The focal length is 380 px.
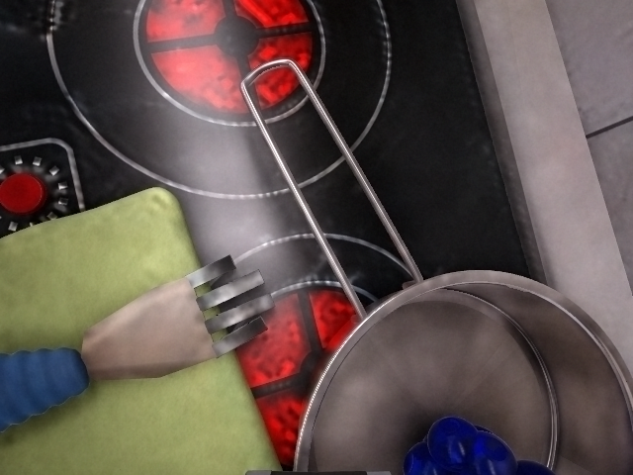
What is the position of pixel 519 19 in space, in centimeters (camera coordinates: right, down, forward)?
(8.1, -8.7, 15.2)

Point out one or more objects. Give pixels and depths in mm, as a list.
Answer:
- silver pot (488, 364): 130 mm
- fork (130, 341): 104 mm

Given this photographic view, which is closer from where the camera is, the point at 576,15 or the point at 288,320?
the point at 288,320

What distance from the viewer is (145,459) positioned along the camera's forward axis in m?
0.105

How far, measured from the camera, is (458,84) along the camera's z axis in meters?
0.140

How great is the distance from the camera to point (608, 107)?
141 millimetres

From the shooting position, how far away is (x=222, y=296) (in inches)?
4.38

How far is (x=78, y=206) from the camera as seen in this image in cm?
11.3

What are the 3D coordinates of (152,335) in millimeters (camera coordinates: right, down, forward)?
(-46, 27, 106)

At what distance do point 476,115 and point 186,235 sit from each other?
0.363 feet

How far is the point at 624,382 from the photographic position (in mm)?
108

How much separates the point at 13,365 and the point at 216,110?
0.089 meters

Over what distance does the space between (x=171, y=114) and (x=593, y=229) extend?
161 mm

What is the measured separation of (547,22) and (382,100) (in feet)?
0.272

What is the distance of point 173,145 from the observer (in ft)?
0.393

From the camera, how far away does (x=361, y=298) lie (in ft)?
0.413

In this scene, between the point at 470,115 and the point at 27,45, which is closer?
the point at 27,45

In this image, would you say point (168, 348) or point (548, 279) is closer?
point (168, 348)
